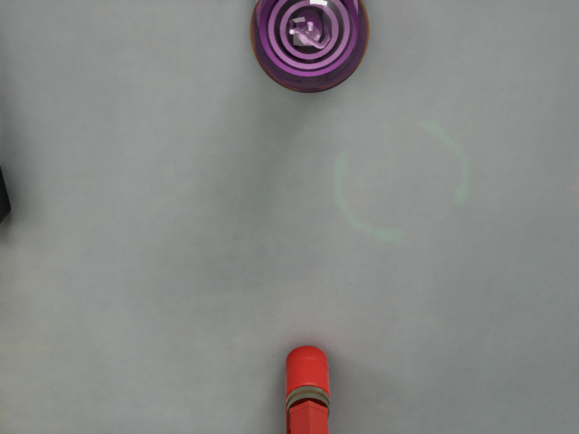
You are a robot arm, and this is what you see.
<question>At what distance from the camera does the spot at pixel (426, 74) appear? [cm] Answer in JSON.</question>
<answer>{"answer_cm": 14.4}</answer>
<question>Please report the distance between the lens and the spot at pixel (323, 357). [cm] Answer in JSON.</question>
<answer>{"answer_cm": 18.2}</answer>
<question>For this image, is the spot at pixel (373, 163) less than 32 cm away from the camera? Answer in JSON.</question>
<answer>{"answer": true}</answer>
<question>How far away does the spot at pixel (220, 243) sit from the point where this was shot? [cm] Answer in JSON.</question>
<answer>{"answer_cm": 16.7}</answer>
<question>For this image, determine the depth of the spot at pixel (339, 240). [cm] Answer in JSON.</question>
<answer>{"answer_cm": 16.6}</answer>
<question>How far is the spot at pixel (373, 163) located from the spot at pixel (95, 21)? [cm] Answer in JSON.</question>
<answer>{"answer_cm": 7.1}</answer>
